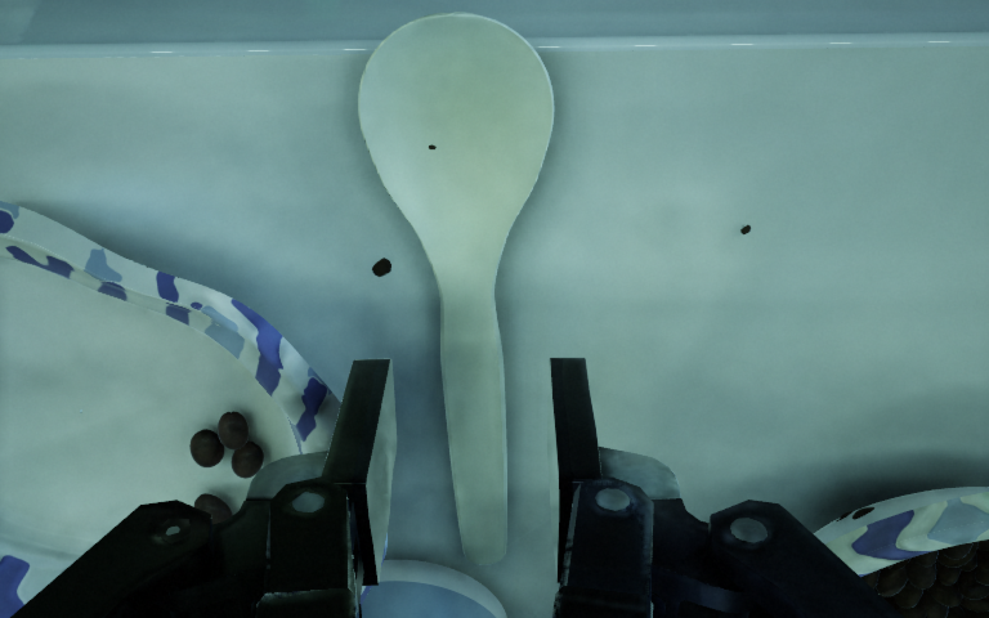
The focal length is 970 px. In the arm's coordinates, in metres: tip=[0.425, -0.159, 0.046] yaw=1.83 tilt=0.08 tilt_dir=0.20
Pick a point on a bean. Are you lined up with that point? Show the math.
Bean: pixel (237, 431)
Where the gripper would land: (473, 315)
Gap right in the image: about -0.057 m
Gap up in the image: about -0.034 m
Image right, in the arm's axes = (cos(yaw), sin(yaw)) = (cos(1.83), sin(1.83)) = (-0.256, 0.967)
Image up, in the arm's axes = (-sin(yaw), cos(yaw)) = (-0.967, -0.256)
Move = gap right * image right + gap up * image up = -0.057 * (-0.256, 0.967) + (-0.034) * (-0.967, -0.256) = (0.047, -0.046) m
Target = tip + move = (0.425, -0.159) + (0.047, -0.046) = (0.472, -0.205) m
Length of the move = sqrt(0.047^2 + (-0.046)^2) = 0.066 m
Lined up (within 0.02 m)? 0.066 >= 0.02, so no
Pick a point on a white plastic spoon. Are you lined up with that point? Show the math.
White plastic spoon: pixel (461, 231)
Where the gripper would land: (473, 315)
Gap right in the image: about -0.002 m
Gap up in the image: about 0.020 m
Image right, in the arm's axes = (cos(yaw), sin(yaw)) = (cos(1.83), sin(1.83)) = (-0.256, 0.967)
Image up, in the arm's axes = (-sin(yaw), cos(yaw)) = (-0.967, -0.256)
Move = gap right * image right + gap up * image up = -0.002 * (-0.256, 0.967) + 0.020 * (-0.967, -0.256) = (-0.019, -0.007) m
Target = tip + move = (0.425, -0.159) + (-0.019, -0.007) = (0.406, -0.166) m
Length of the move = sqrt((-0.019)^2 + (-0.007)^2) = 0.02025 m
Lined up (within 0.02 m)? 0.02025 >= 0.02, so no
